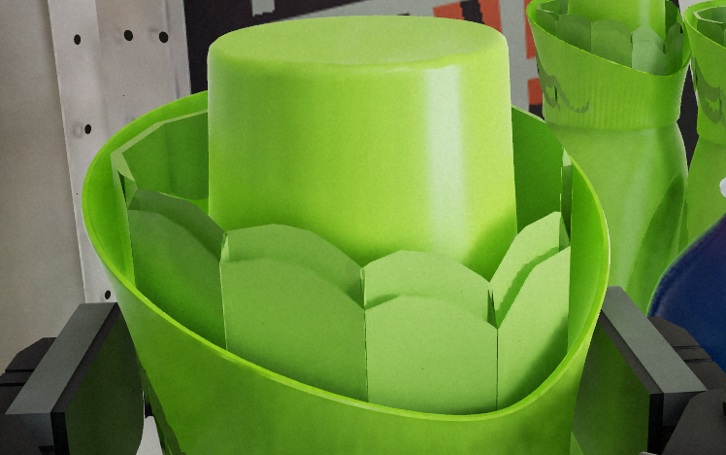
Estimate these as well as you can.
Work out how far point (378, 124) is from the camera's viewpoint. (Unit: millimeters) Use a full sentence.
The depth of point (378, 124) is 109 mm.
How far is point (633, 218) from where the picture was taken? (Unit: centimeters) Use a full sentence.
Measured from the camera, point (633, 218) is 39.6 cm away.
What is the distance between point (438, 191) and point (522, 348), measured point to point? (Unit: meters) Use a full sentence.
The direct distance between point (438, 191) and point (522, 348) works out to 0.021 m.
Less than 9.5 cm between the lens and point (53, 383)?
Nope.
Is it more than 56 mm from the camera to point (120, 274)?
Yep.
